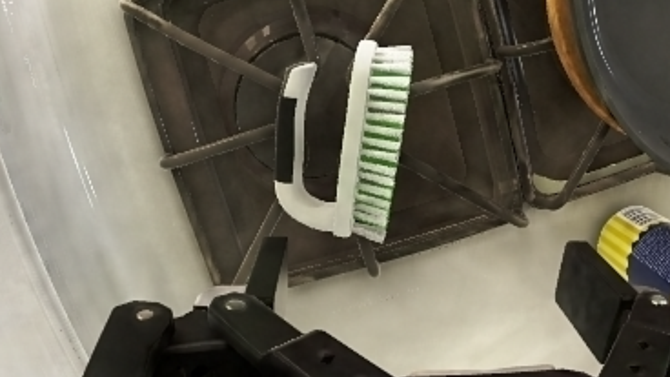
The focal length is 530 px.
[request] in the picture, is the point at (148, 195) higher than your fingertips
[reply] yes
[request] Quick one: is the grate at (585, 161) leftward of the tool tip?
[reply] no
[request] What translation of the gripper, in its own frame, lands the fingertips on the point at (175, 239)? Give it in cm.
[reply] 13.5cm to the left; 6.9cm down; 16.8cm forward
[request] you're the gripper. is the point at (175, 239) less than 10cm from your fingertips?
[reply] no
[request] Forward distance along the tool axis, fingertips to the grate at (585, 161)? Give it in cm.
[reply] 13.5cm
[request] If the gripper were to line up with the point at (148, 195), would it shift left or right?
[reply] left
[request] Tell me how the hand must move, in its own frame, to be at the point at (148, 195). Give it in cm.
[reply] 15.2cm to the left; 3.8cm down; 16.9cm forward
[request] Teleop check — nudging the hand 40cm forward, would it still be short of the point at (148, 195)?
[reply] no
